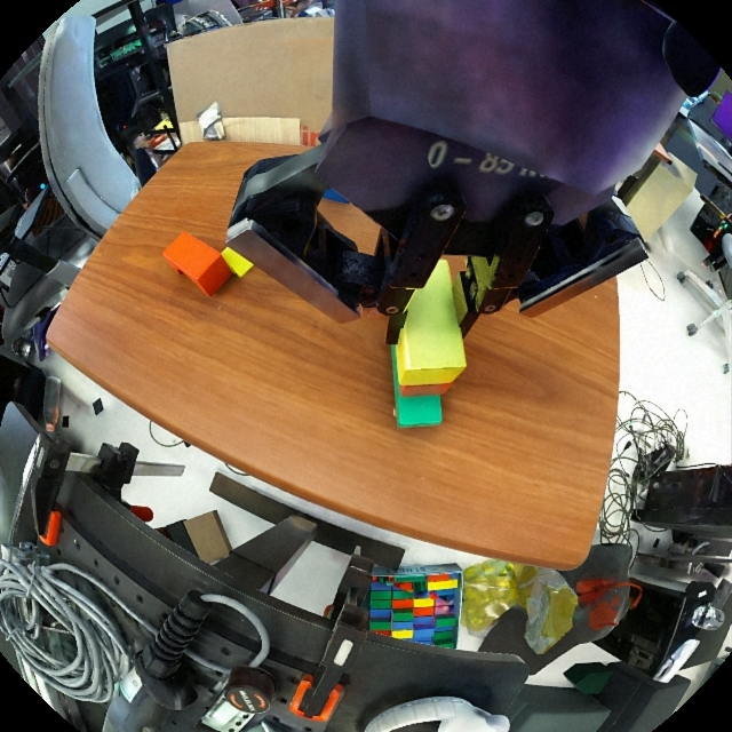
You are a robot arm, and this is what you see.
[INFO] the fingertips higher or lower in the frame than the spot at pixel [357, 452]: higher
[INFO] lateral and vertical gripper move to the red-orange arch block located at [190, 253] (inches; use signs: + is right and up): (-7, 4)
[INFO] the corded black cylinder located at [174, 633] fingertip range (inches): 10
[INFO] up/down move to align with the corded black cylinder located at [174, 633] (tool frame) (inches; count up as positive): -8
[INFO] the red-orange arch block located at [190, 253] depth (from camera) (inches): 9
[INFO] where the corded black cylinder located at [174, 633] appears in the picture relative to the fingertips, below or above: below
